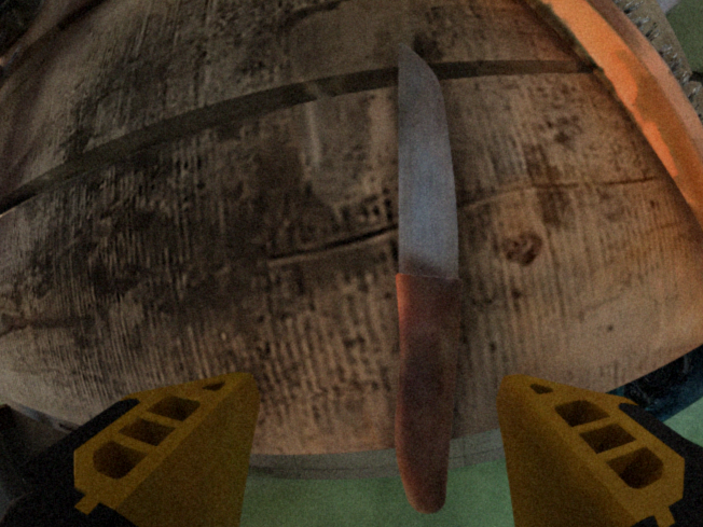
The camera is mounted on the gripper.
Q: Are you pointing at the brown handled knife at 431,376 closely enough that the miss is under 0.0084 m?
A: no
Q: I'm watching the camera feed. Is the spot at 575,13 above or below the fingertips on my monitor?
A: above
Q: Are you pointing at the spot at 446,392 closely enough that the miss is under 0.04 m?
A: yes
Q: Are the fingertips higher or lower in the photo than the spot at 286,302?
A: lower
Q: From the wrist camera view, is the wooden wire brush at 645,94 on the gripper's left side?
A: no
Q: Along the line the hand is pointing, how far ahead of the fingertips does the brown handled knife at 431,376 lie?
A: 1.0 cm
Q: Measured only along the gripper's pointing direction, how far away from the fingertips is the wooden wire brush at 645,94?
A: 4.8 cm
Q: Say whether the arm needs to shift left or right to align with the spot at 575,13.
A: right
